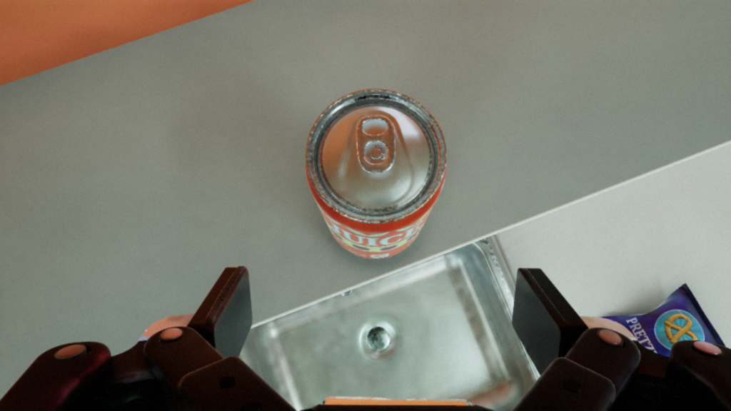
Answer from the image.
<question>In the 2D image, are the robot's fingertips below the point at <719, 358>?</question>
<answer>No.</answer>
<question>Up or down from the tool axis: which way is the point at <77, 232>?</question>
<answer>Down.</answer>
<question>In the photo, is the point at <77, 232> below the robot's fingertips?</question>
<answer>No.</answer>
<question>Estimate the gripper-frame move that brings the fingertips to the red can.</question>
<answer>0.2 inches to the right, then 1.0 inches up, then 0.8 inches forward.</answer>
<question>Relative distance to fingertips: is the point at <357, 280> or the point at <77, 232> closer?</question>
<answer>The point at <357, 280>.</answer>
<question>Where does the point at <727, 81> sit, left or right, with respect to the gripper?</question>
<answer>Right.</answer>
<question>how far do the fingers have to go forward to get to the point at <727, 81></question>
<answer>Roughly 6.1 inches.</answer>
